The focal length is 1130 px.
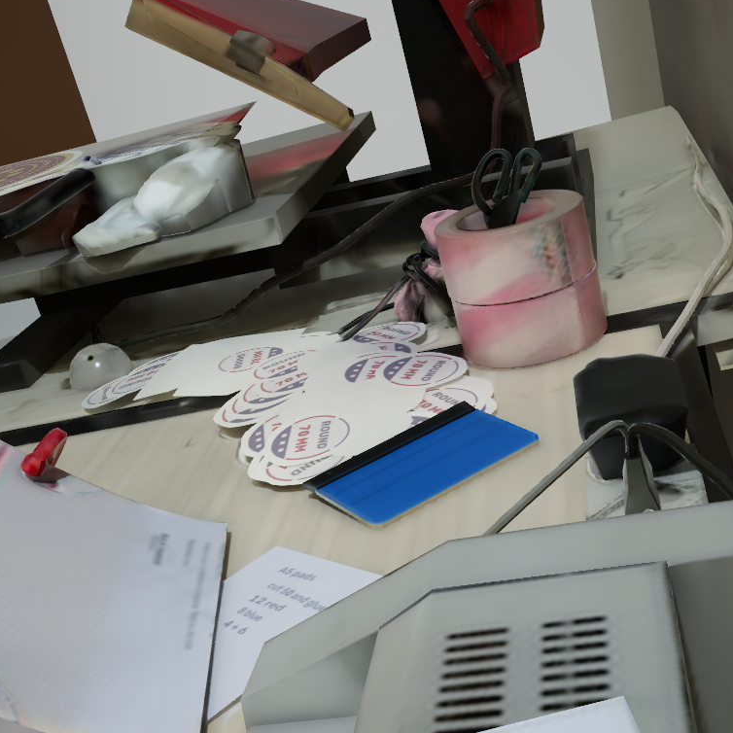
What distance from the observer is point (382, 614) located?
0.404m

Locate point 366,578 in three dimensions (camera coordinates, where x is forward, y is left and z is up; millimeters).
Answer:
(610, 0, -115)

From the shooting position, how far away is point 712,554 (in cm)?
36.7

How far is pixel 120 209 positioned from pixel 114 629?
551 mm

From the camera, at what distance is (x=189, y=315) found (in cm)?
124.0

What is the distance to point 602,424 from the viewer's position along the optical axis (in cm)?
58.8

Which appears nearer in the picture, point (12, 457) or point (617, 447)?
point (617, 447)

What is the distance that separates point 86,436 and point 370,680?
64.3 cm

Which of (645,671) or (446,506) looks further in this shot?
(446,506)

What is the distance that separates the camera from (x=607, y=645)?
1.096 feet

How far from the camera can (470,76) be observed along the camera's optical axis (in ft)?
3.473

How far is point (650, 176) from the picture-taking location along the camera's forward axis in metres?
1.288

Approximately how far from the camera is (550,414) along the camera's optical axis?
0.761 m

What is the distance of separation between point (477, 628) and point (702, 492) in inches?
9.80

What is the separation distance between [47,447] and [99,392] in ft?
1.234

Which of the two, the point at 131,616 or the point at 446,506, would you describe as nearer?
the point at 131,616

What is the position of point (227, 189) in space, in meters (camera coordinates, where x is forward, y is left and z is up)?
(1.034, 0.125, 0.160)

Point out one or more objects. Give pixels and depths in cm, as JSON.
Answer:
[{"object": "blue squeegee", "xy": [443, 446], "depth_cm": 74.0}, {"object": "pink tape roll", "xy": [472, 265], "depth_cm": 83.1}]
